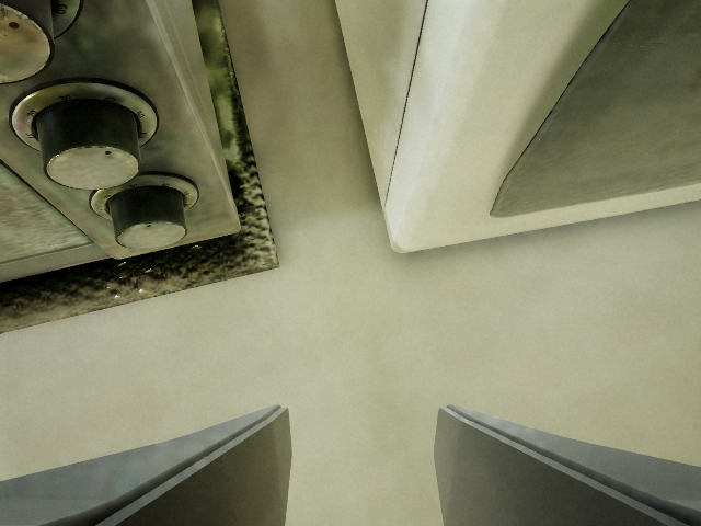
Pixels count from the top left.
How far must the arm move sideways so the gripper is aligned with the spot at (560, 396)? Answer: Right: 11.5 cm.
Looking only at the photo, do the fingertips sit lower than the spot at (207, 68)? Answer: Yes.
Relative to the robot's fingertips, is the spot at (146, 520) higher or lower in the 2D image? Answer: Lower.
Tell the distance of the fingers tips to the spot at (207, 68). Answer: 33.8 cm.
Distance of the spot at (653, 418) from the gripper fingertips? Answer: 28.4 cm.
